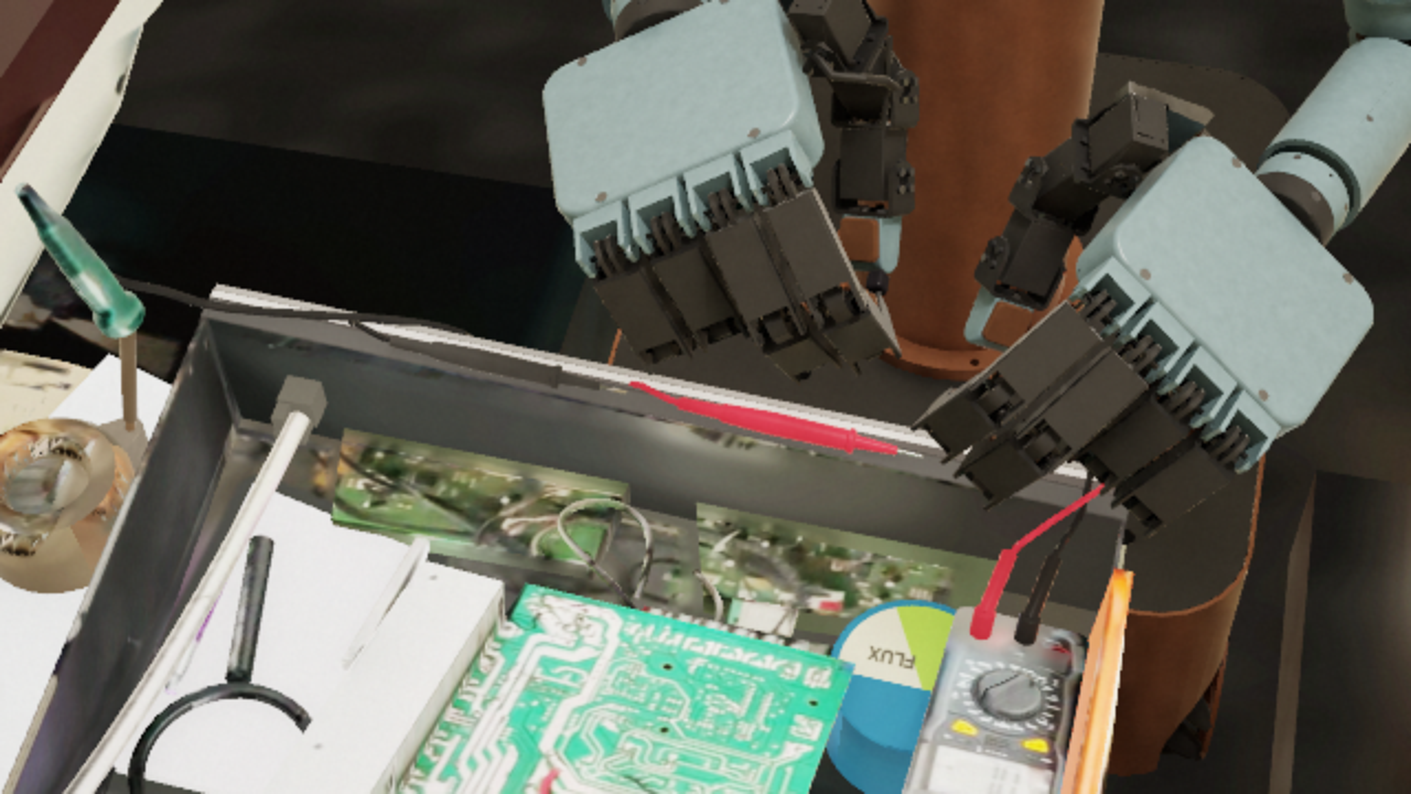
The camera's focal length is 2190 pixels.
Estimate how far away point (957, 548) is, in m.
1.066
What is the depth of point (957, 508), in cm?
104.0
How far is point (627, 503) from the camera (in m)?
1.103
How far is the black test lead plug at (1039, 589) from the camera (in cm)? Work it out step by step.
Physical size ≈ 4.3 cm
Endpoints: (1022, 643), (1051, 553)
Size in the image = √((1051 − 1022)² + (643 − 553)²) = 95 px
Distance = focal length × physical size ÷ size in the image = 2190 × 4.3 ÷ 95 = 99.1 cm
